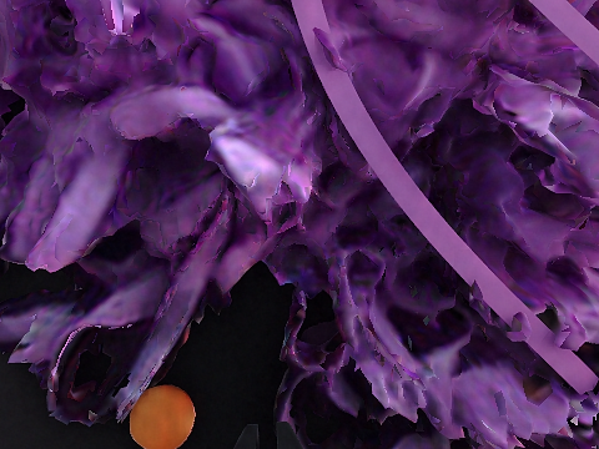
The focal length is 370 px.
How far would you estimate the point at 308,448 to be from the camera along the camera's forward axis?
0.449 ft

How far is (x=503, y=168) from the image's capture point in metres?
0.127

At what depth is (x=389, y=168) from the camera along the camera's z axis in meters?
0.114

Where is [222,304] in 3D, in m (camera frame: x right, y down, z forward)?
(-0.028, 0.030, 0.137)

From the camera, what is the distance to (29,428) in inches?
5.18

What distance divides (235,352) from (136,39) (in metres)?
0.109

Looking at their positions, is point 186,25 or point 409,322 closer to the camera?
point 186,25

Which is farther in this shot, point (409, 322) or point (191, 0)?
point (409, 322)

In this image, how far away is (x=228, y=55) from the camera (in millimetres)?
104

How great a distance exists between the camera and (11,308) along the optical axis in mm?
135

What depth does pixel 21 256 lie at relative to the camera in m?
0.117

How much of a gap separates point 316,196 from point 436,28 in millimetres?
62

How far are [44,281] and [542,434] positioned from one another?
0.599 feet

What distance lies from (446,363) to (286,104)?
10.0 cm

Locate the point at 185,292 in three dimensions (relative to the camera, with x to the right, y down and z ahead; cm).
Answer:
(-4.1, 2.5, 13.4)

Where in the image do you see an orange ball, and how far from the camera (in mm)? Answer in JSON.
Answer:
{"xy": [156, 422], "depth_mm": 125}

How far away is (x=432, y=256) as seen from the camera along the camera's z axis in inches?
5.58
